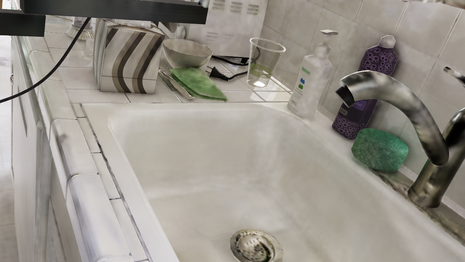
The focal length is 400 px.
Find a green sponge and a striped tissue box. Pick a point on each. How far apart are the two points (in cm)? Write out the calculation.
Green sponge: pixel (382, 157), depth ≈ 76.1 cm
Striped tissue box: pixel (127, 69), depth ≈ 79.7 cm
Difference across the image ≈ 52.5 cm
Depth difference = 79.7 - 76.1 = 3.6 cm
Straight-line distance = sqrt(difference across the image^2 + depth difference^2) = sqrt(52.5^2 + 3.6^2) = 52.6 cm
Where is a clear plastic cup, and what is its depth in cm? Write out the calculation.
Position in the image: (262, 53)
Opposite edges: (248, 83), (270, 40)
Size in the image = sqrt((270 - 248)^2 + (83 - 40)^2) = 48 px
Real size ≈ 12.9 cm
Distance = focal length * real size / size in the image = 400 * 12.9 / 48 = 107.5 cm
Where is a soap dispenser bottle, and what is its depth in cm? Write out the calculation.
Position in the image: (308, 97)
Opposite edges: (299, 117), (330, 29)
Size in the image = sqrt((330 - 299)^2 + (117 - 29)^2) = 93 px
Real size ≈ 20.5 cm
Distance = focal length * real size / size in the image = 400 * 20.5 / 93 = 88.2 cm
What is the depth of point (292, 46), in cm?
108.8
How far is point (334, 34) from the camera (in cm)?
87.3
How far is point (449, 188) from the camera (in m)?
0.739
